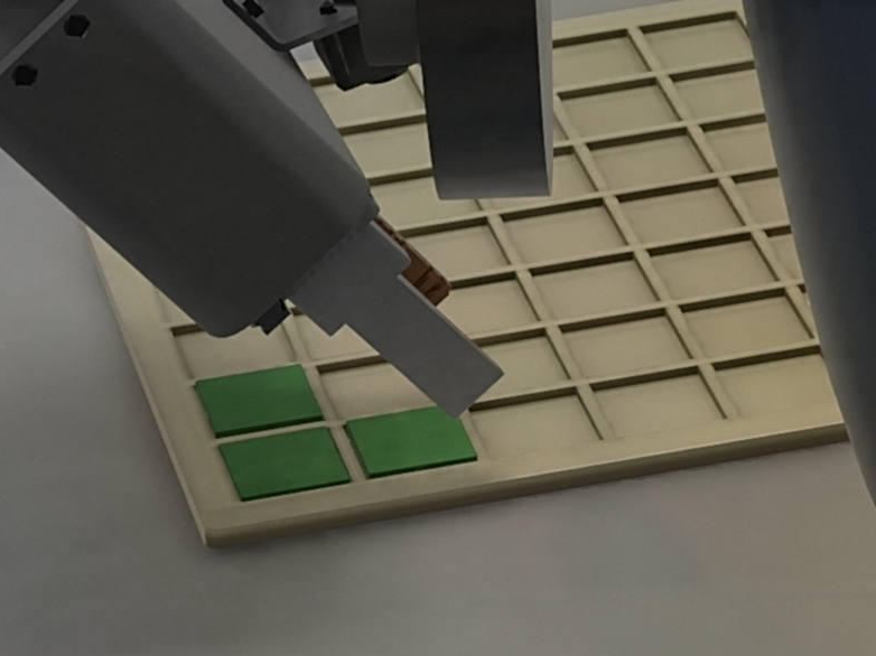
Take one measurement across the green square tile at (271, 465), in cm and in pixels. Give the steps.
Actual size ≈ 2.5 cm
Opposite edges: (228, 473), (338, 454)
Size in the image = √((338 − 228)² + (473 − 454)²) = 112 px
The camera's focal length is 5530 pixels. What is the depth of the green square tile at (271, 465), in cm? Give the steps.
Depth = focal length × actual size / size in the image = 5530 × 2.5 / 112 = 123.4 cm
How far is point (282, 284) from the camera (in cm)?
114.6
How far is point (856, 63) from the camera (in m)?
0.715
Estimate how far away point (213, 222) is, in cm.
113.4
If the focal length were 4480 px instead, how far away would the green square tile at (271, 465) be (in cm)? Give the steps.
Depth = focal length × actual size / size in the image = 4480 × 2.5 / 112 = 100.0 cm
